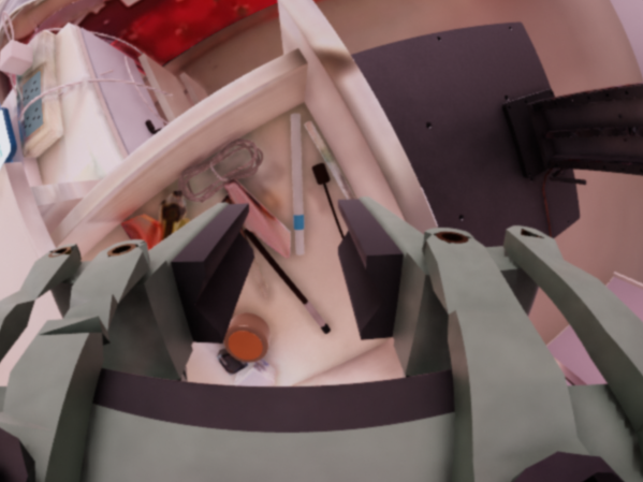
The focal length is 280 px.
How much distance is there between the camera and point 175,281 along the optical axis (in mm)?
53

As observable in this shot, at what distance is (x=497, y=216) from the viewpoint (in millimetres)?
510

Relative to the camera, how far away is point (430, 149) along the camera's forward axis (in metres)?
0.469

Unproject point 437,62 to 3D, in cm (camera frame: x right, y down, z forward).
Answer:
(22.2, -33.8, 43.0)

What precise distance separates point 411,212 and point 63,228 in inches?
9.21

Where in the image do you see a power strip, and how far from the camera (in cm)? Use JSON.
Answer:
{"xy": [43, 78], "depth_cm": 16.7}

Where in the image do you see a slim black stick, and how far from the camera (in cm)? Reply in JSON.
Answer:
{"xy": [261, 250], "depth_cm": 24.7}

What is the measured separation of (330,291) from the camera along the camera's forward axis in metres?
0.268

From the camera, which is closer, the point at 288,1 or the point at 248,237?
the point at 288,1

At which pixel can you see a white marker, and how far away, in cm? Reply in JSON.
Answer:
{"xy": [296, 164], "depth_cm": 23.0}

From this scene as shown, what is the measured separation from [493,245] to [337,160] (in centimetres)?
46.0

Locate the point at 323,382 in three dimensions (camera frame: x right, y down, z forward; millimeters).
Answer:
(3, 150, 273)

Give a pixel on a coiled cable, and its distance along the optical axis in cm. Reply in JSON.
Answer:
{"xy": [189, 193], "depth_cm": 22.5}

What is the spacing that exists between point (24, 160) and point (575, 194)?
1071mm

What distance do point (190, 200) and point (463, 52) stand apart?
563mm

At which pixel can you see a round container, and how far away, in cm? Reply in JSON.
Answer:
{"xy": [251, 323], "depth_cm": 24.6}

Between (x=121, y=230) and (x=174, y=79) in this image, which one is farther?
(x=174, y=79)

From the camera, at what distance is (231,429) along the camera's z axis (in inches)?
0.73

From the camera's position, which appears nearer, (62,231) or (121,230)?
(62,231)

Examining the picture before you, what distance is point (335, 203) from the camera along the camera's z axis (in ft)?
0.817

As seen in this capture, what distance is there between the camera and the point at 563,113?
0.364m

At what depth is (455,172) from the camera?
1.581ft
